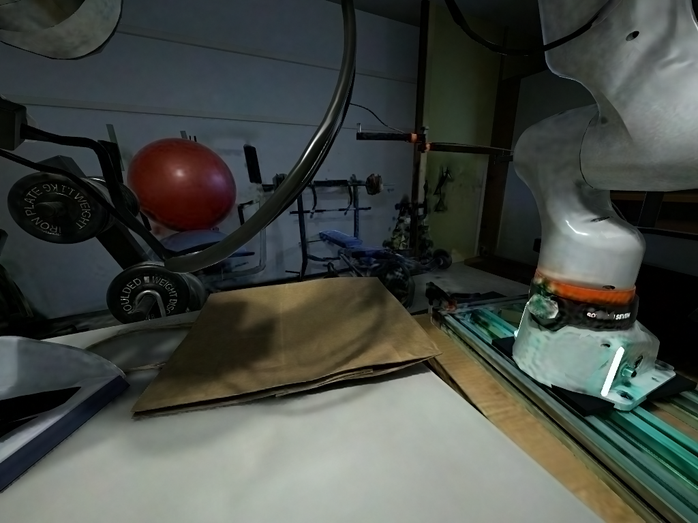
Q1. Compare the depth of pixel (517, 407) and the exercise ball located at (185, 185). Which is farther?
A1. The exercise ball located at (185, 185)

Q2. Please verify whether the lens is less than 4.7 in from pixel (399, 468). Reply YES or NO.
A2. NO

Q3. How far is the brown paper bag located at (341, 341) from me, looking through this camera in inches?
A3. Roughly 12.9 in

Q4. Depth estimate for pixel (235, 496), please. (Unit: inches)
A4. Roughly 7.1 in

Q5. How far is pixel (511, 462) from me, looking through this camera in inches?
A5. Roughly 7.8 in

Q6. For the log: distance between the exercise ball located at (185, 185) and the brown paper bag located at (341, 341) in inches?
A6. Roughly 60.2 in

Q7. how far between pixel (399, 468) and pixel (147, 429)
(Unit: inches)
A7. Roughly 8.3 in

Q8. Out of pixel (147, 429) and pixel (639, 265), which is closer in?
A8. Pixel (147, 429)

